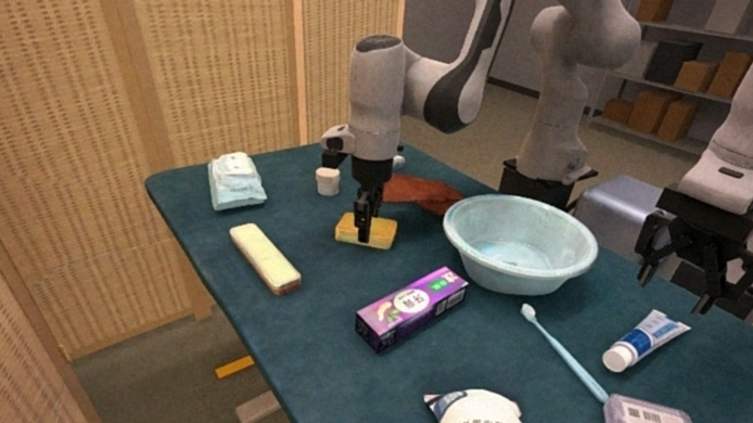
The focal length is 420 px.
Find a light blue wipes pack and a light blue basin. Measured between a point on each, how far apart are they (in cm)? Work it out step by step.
Light blue wipes pack: at (237, 180), depth ≈ 86.4 cm
Light blue basin: at (546, 246), depth ≈ 82.0 cm
Offset across the image ≈ 63.6 cm
Depth offset = 86.4 − 82.0 = 4.4 cm
Total distance = √(offset across the image² + depth offset²) = √(63.6² + 4.4²) = 63.8 cm
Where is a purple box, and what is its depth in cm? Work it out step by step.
Location: (433, 291)
Opposite edges: (401, 289), (423, 325)
Apparent span = √((423 − 401)² + (325 − 289)²) = 42 px
Real span ≈ 6.4 cm
Distance from the camera = focal length × real span ÷ apparent span = 420 × 6.4 ÷ 42 = 64.0 cm
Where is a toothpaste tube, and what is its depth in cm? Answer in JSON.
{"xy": [638, 342], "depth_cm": 59.0}
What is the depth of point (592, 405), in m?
0.547
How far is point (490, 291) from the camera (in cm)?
72.3
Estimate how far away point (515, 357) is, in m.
0.604
